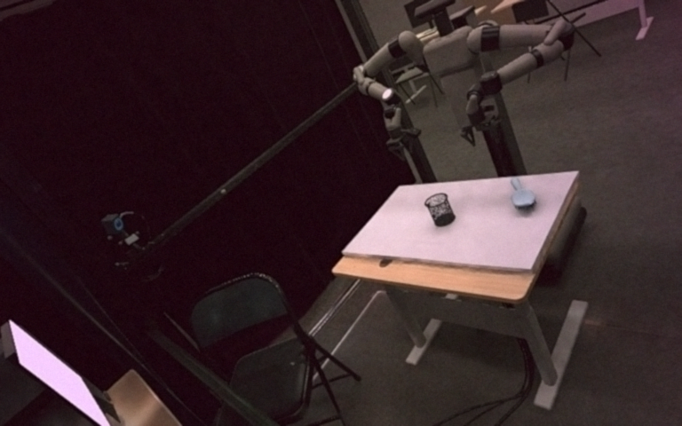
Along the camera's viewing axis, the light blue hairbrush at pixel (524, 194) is 1.3 m out.
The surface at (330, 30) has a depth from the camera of 2.6 m.
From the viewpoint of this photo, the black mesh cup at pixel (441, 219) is 1.5 m away.
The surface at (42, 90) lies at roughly 1.7 m from the camera.
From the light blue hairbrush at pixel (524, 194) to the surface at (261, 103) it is 1.6 m.
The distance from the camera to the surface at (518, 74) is 1.3 m.
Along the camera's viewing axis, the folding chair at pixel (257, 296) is 1.6 m out.
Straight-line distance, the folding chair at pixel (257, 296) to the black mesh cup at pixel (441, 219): 0.8 m.
